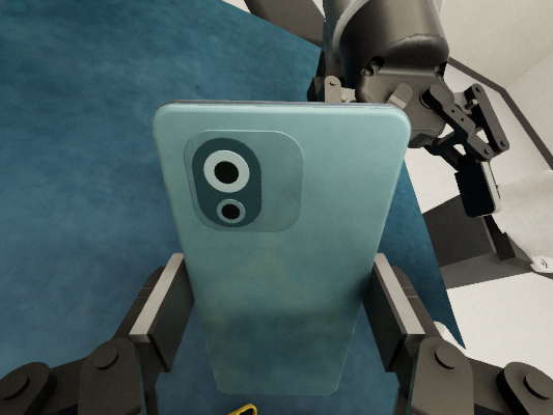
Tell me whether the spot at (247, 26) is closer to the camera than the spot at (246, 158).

No.

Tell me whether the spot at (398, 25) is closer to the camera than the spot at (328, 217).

No.

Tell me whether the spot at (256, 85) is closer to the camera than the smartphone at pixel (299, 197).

No.

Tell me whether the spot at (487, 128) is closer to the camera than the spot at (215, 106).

No.

